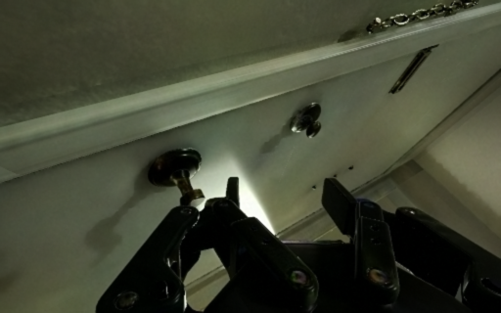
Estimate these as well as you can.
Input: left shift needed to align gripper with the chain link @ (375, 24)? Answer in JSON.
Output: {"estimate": false}
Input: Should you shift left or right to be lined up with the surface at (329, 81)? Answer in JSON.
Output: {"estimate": "right"}
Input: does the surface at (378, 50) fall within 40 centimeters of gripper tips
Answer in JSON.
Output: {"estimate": true}
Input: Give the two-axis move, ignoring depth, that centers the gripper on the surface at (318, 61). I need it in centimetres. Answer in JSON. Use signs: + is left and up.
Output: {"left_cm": -5.2, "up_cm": 9.4}
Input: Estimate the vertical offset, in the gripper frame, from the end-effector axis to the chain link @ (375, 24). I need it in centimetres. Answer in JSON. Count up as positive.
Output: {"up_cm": 13.1}
